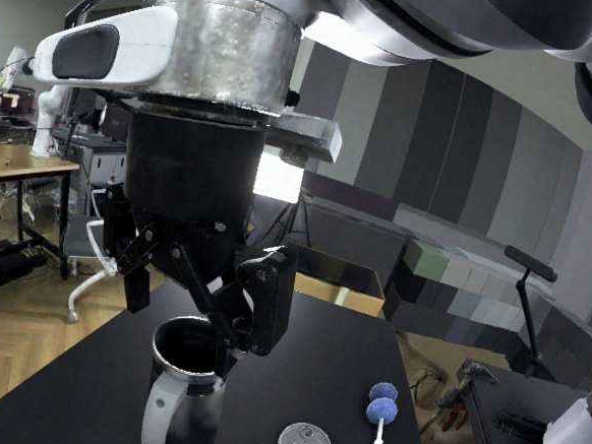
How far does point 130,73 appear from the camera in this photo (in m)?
0.086

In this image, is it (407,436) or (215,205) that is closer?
(215,205)

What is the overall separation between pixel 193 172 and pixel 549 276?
708 millimetres

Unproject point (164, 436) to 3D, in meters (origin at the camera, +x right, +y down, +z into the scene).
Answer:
(-0.111, 0.188, 0.175)

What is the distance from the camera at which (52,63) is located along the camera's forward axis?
0.070 metres

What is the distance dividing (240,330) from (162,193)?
88 mm

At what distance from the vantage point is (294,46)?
0.114 m

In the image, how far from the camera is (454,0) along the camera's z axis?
0.053 metres

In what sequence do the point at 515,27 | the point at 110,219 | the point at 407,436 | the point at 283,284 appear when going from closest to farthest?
the point at 515,27 < the point at 283,284 < the point at 110,219 < the point at 407,436

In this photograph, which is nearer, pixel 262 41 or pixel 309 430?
pixel 262 41

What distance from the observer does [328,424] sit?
42.0 cm

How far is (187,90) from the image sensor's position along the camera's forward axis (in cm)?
9.3

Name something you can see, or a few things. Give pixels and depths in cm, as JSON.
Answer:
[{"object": "stick", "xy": [385, 410], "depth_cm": 42.3}, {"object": "silver flask", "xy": [184, 416], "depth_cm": 21.5}]

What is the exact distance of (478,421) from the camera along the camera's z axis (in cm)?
36.9

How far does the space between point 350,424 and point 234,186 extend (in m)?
0.518

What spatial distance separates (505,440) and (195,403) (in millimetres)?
532

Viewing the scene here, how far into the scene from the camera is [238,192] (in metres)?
0.133

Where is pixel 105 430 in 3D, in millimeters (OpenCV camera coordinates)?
(-269, 304, 257)
